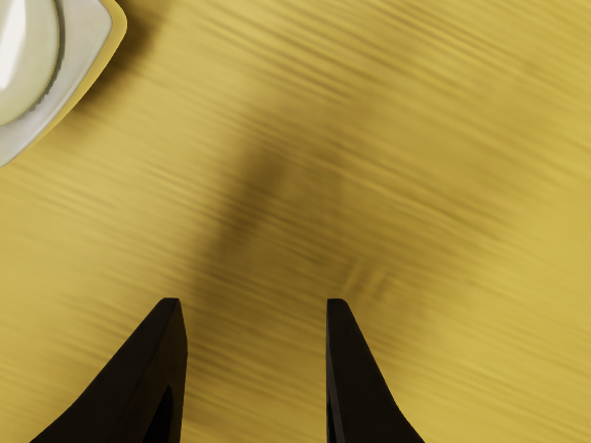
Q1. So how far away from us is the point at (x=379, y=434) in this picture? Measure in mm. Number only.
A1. 82

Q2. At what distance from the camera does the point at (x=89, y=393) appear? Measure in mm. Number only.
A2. 91

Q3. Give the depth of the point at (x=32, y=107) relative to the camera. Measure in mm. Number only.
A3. 187

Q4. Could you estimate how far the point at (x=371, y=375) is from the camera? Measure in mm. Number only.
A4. 94

